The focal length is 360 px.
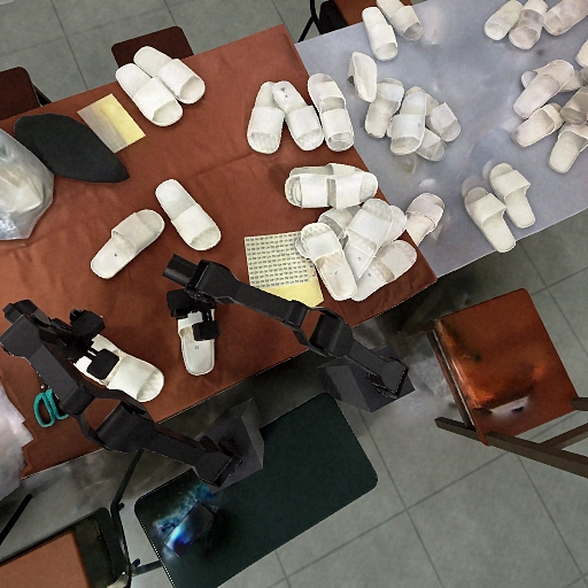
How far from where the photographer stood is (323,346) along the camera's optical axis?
68.1 centimetres

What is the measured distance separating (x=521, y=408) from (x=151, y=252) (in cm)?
141.5

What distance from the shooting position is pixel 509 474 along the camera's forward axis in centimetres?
169.9

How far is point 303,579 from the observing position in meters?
1.549

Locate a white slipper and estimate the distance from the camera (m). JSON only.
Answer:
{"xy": [116, 249], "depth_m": 1.010}

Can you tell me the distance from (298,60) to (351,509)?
1814 mm

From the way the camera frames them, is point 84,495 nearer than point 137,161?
No

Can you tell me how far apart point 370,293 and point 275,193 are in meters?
0.414

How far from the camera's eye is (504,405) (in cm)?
134.9

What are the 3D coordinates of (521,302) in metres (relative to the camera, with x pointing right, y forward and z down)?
(0.912, 1.441, 0.034)

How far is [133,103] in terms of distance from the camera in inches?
44.15

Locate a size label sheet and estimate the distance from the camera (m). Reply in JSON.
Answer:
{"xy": [264, 271], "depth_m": 1.034}

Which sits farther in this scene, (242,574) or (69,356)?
(242,574)

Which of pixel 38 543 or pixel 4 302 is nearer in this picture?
pixel 4 302

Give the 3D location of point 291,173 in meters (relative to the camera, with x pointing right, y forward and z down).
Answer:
(-0.009, 1.092, -0.364)

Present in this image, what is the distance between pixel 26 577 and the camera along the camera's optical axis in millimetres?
1074

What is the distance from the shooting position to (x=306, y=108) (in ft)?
3.587

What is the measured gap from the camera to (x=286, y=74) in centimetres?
118.3

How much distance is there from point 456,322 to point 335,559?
1157mm
